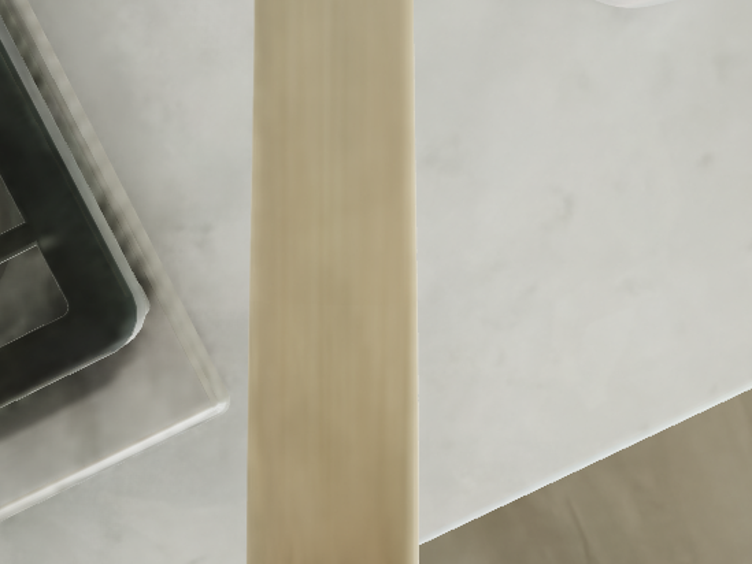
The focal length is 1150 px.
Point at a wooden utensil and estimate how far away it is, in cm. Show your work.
Pixel: (334, 114)
Edges: (248, 377), (417, 377)
Size in the image = 417 − 248 = 169 px
True size ≈ 2.2 cm
Depth = focal length × true size / size in the image = 1150 × 2.2 / 169 = 15.0 cm
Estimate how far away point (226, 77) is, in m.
0.344
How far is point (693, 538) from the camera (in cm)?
135.0
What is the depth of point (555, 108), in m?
0.347
